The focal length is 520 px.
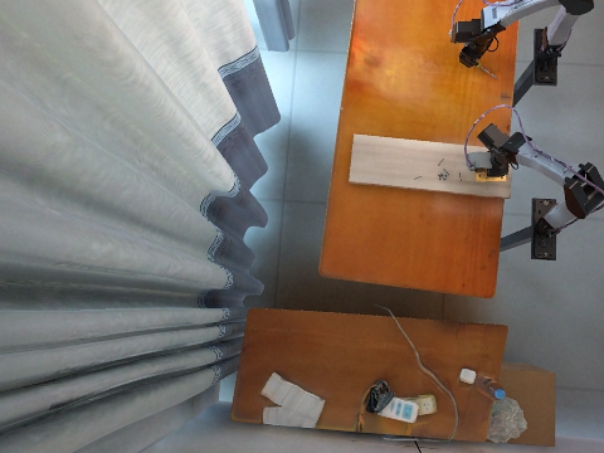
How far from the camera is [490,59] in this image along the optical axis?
5.968ft

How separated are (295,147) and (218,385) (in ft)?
3.932

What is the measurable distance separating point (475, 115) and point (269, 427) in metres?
1.389

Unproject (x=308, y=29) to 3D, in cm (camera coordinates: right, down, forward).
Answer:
(3.8, -103.1, 271.3)

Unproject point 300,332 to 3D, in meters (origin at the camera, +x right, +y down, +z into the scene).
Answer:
(-0.006, 0.398, 1.943)

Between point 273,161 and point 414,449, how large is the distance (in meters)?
1.472

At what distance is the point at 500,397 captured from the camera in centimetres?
163.8

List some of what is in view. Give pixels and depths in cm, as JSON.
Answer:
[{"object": "wooden board", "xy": [388, 161], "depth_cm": 175.9}, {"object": "white paper sheets", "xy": [285, 395], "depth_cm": 191.1}, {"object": "clear bottle", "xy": [490, 388], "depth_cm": 168.4}]

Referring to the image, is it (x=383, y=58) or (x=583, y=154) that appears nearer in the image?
(x=383, y=58)

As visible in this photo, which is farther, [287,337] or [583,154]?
[583,154]

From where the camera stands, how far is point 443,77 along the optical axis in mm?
1822

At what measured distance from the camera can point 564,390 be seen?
2308 mm

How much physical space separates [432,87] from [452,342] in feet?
3.065

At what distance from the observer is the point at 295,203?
2.564m

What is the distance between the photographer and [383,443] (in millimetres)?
1880

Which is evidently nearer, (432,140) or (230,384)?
(432,140)

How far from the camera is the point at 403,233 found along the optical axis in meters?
1.758

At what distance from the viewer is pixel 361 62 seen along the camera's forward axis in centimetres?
185.3
